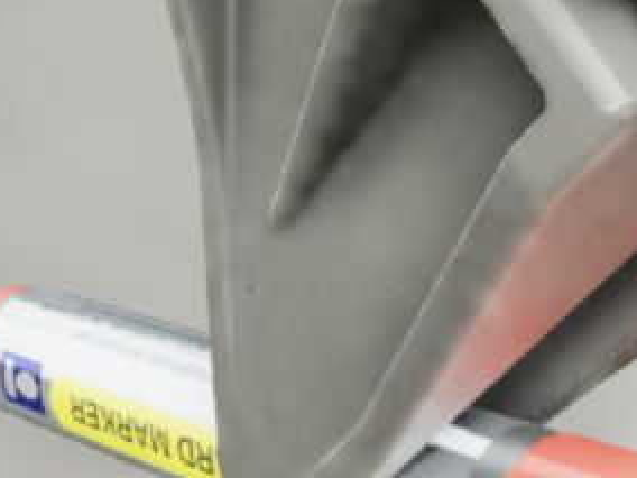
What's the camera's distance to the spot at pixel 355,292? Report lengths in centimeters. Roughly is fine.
The depth is 13 cm.
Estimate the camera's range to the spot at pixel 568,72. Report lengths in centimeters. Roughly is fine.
8 cm.
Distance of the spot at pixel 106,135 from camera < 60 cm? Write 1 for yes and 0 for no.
1
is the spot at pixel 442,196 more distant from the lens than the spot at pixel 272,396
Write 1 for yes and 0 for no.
0
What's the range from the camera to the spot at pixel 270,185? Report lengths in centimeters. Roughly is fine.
Roughly 13 cm.
